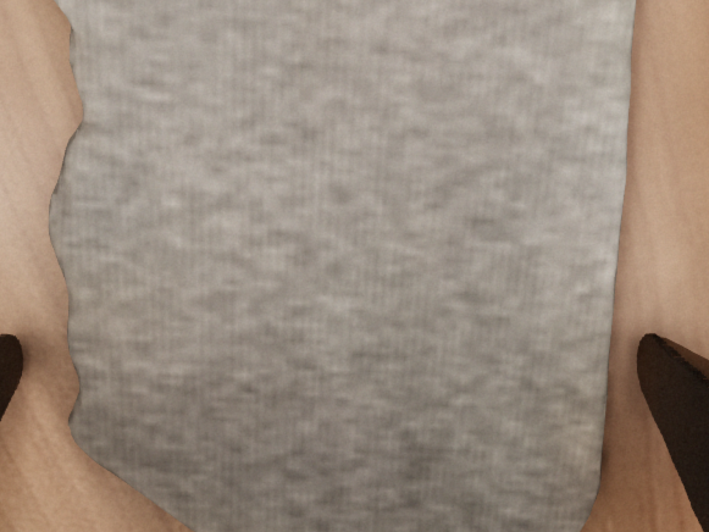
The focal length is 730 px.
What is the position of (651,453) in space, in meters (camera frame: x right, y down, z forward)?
(0.045, 0.028, 0.109)

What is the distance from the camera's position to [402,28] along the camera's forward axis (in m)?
0.088

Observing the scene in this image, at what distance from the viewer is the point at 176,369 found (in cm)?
10.0

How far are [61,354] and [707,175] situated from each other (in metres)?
0.093

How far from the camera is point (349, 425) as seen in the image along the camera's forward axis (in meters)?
0.103

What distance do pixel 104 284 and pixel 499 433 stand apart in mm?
58

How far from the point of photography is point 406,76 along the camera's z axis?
8.9 centimetres

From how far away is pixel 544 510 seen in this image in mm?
106

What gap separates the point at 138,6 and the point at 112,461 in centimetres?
6.2

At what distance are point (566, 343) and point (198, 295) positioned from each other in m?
0.050

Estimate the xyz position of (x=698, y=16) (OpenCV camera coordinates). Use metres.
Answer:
(0.044, -0.032, 0.092)

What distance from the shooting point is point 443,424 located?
102 millimetres

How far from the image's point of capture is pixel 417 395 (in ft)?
0.332

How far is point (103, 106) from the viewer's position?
0.297 feet

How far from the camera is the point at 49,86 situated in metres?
0.095

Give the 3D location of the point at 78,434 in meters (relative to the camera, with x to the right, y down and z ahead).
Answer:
(-0.039, 0.024, 0.103)

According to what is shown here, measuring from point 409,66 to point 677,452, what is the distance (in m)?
0.058

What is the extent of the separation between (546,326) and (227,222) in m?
0.045
